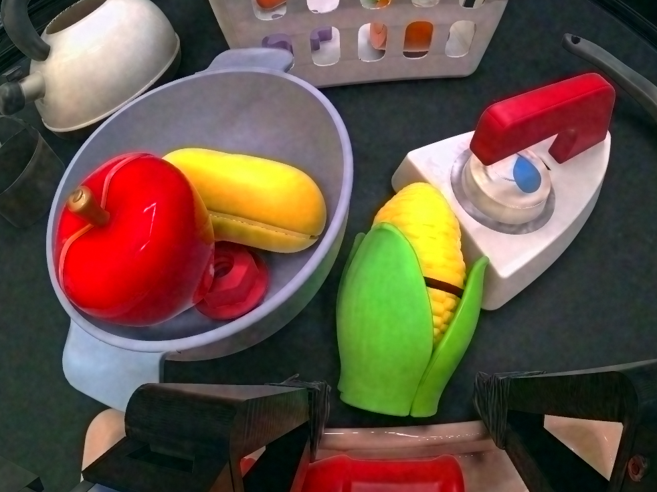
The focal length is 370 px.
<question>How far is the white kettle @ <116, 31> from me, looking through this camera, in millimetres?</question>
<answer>About 180 mm from the camera.</answer>
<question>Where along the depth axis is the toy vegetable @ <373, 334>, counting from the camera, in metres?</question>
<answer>About 0.103 m.</answer>
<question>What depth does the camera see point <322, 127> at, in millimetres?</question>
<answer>Roughly 139 mm.</answer>
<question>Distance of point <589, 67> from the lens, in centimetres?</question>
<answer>Approximately 21.8 cm.</answer>
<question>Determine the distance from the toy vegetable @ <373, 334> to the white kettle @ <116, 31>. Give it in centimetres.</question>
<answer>About 22.8 cm, straight-line.</answer>
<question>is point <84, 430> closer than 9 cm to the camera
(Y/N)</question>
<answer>N</answer>
